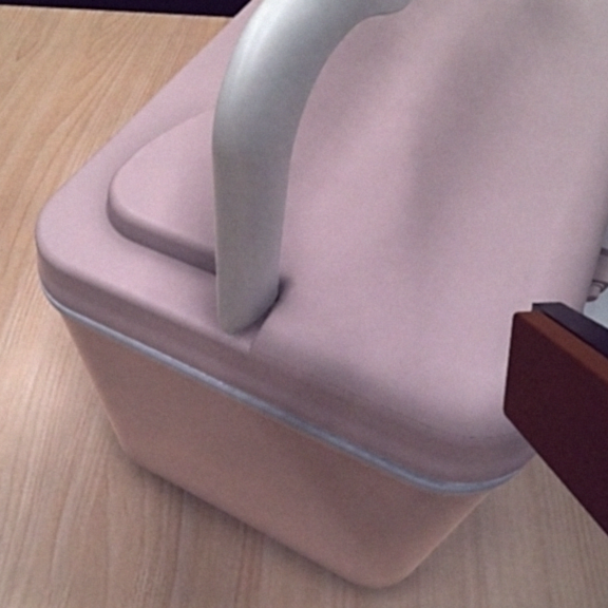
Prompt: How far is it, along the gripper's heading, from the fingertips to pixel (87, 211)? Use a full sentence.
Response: The along-axis distance from the fingertips to pixel (87, 211) works out to 4 in.

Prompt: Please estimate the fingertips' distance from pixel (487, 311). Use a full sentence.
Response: Pixel (487, 311) sits 4 in from the gripper's fingertips.

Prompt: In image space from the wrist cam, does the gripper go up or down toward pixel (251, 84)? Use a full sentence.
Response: To face pixel (251, 84) head-on, the arm should shift in its camera frame up.

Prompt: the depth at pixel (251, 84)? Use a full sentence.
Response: Pixel (251, 84) sits 4 in from the camera.

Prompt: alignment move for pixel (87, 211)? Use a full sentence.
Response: For the TCP to aim directly at pixel (87, 211), the required in-plane correction is 2 in left and 0 in up.

